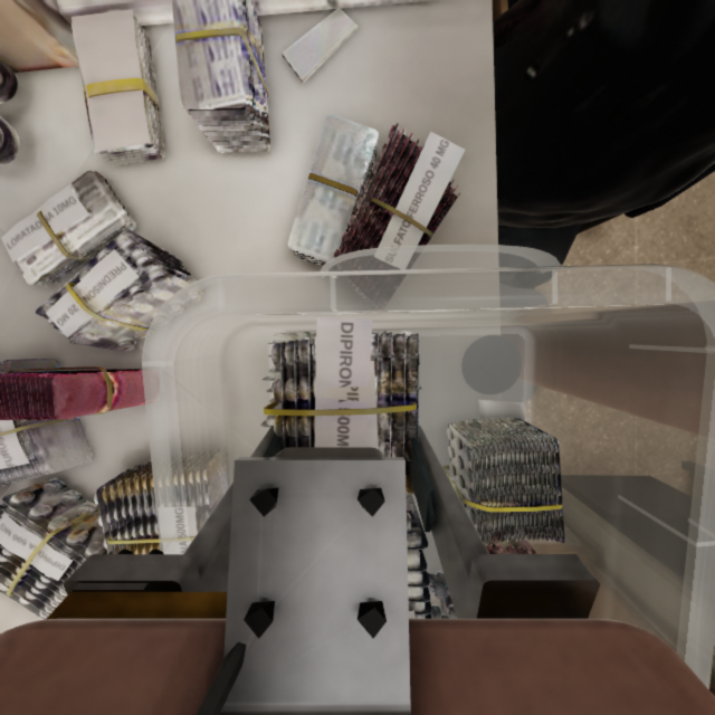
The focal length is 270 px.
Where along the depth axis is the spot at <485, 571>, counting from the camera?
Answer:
Approximately 63 mm.
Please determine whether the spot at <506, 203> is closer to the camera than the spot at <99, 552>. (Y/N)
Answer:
N.
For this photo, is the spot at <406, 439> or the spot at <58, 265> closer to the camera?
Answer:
The spot at <406, 439>.
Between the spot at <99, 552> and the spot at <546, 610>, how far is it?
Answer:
Approximately 307 mm.
